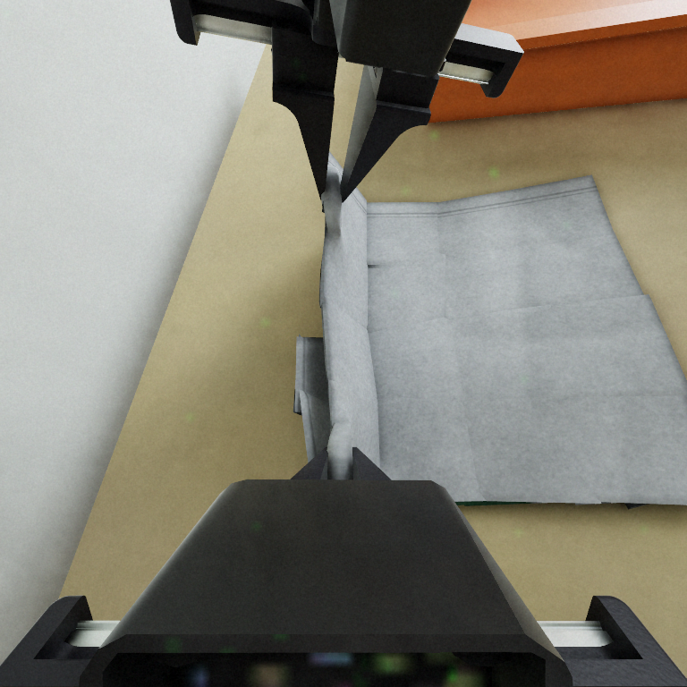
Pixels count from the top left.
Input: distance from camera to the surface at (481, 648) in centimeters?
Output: Approximately 2.3 centimeters
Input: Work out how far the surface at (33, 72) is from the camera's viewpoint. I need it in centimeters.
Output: Approximately 32.2 centimeters
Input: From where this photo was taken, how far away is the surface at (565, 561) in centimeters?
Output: Approximately 20.9 centimeters
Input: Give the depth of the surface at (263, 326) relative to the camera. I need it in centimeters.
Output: Approximately 32.1 centimeters
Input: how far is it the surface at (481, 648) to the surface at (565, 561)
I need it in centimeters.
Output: Approximately 26.1 centimeters
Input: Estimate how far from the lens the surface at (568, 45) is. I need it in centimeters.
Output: Approximately 27.3 centimeters
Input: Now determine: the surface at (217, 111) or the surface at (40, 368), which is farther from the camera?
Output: The surface at (217, 111)
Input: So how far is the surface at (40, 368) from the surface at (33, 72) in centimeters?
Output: Approximately 30.7 centimeters
